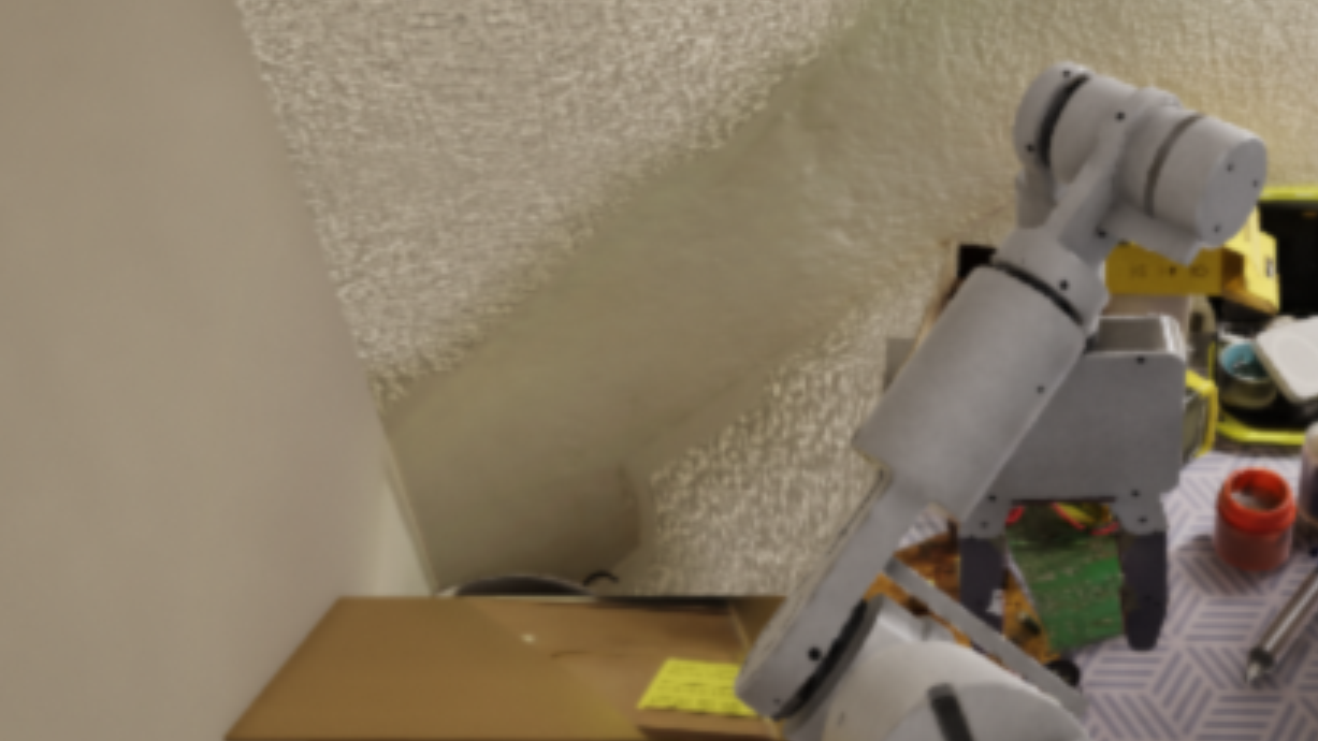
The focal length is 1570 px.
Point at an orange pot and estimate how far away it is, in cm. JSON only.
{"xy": [1258, 510], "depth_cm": 130.4}
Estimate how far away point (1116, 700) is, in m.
1.218
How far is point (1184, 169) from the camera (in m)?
0.814
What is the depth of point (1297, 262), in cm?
150.7
